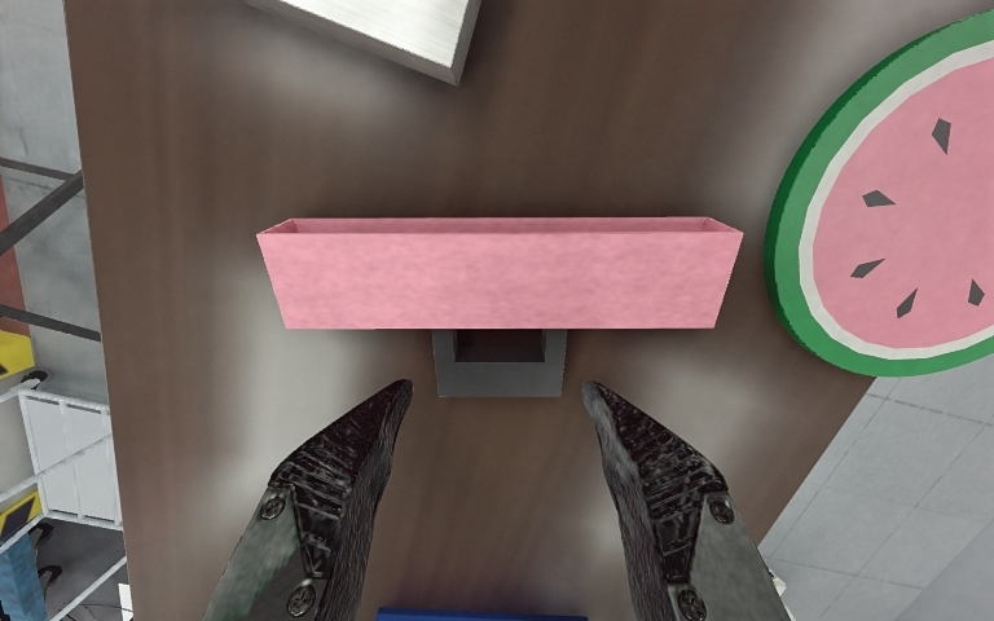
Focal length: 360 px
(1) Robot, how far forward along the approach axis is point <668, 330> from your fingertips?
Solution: About 13mm.
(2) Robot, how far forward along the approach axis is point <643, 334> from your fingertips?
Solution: About 13mm.
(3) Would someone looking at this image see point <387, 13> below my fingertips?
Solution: No.
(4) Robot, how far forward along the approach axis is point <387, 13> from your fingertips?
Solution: About 24mm.
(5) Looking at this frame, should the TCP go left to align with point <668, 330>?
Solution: no
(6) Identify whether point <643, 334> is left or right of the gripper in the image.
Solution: From what I can see, right.
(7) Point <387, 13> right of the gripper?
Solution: no
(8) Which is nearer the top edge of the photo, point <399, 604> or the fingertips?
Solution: The fingertips are nearer the top of the photo than point <399, 604>.
